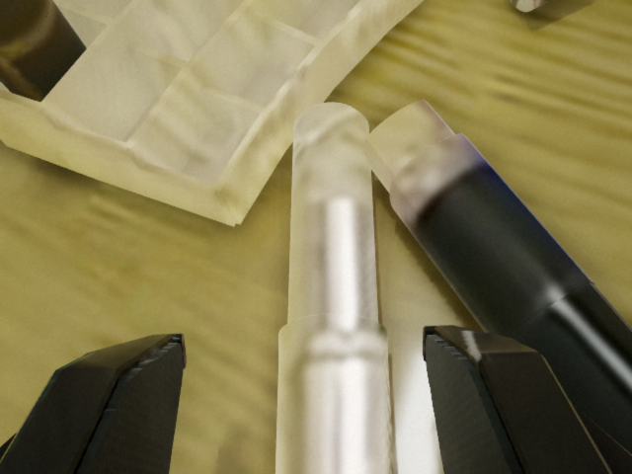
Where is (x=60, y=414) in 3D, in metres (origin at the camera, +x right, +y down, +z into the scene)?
(-0.025, 0.017, 0.066)

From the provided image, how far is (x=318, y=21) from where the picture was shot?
17.5cm

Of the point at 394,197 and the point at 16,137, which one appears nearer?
the point at 394,197

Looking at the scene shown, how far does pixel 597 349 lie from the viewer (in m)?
0.110

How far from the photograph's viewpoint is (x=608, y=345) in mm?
110

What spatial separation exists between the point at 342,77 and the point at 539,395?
0.117 m

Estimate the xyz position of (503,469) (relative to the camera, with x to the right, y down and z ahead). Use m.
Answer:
(0.017, 0.021, 0.060)

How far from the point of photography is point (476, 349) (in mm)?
77

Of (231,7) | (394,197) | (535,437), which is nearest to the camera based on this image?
(535,437)

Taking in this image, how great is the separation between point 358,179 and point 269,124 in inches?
0.99

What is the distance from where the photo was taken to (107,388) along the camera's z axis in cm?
7.0

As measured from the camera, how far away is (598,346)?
0.110 metres

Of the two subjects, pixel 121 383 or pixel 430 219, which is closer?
pixel 121 383

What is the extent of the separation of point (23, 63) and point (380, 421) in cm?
10.5

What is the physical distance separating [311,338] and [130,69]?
0.083 metres

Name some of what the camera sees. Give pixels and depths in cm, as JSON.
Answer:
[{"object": "black lipstick", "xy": [518, 284], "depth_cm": 11.8}, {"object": "silver lipstick", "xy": [342, 279], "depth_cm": 12.6}]

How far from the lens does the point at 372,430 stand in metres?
0.113

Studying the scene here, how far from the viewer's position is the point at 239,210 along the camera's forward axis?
15.2 cm
